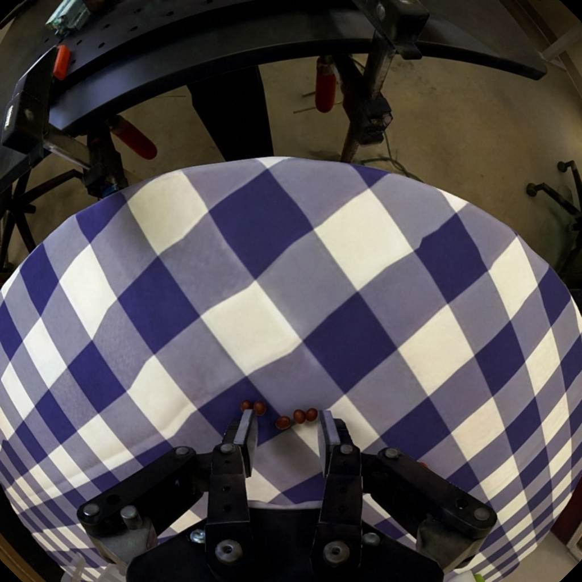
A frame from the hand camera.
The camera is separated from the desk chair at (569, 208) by 72.8 cm.
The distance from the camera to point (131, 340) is 15.0 cm.
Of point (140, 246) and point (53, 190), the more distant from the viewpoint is point (53, 190).
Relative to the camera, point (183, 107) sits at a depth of 84.8 cm.
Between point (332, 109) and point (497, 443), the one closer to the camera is point (497, 443).
